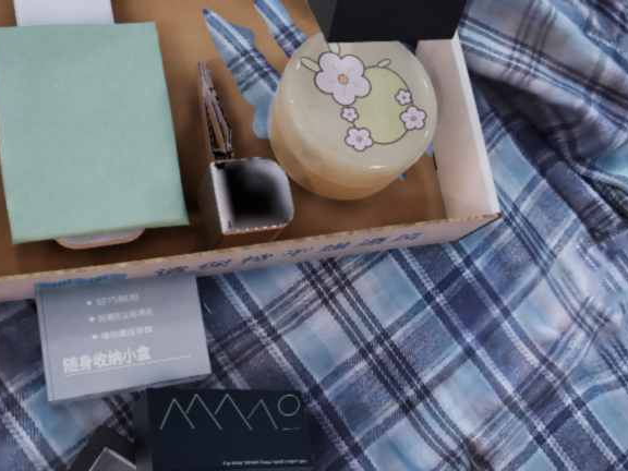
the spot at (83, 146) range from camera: 34 centimetres
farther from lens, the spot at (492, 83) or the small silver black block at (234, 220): the spot at (492, 83)
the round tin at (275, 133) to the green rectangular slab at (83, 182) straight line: 9 centimetres
